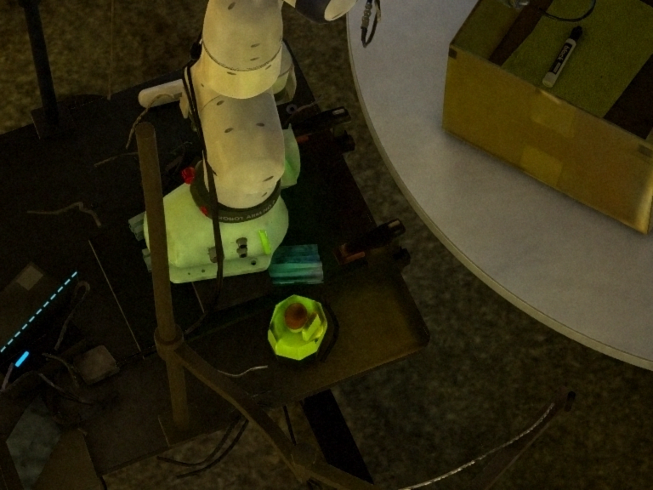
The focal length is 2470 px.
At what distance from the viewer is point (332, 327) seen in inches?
150.09

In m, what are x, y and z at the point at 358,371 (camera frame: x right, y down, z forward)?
(0.049, 0.193, 3.778)

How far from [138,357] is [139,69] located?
124.2 cm

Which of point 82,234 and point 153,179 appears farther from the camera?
point 82,234

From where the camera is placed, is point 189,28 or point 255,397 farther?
point 189,28

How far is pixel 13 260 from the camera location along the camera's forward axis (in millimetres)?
3864

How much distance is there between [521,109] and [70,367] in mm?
794

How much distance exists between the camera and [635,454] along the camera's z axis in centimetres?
451.4

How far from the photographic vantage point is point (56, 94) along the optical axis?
4861 millimetres

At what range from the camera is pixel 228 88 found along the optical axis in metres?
3.388

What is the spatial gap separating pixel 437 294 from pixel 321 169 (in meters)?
0.784

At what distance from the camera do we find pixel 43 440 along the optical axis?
3.692m

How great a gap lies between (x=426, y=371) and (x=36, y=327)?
1.025 metres

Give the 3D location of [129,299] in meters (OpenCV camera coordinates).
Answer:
(-0.305, 0.084, 3.819)

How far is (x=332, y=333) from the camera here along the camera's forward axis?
3808 mm

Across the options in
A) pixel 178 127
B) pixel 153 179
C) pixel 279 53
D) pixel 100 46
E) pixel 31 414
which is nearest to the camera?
pixel 153 179

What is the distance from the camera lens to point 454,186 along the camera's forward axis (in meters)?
3.946

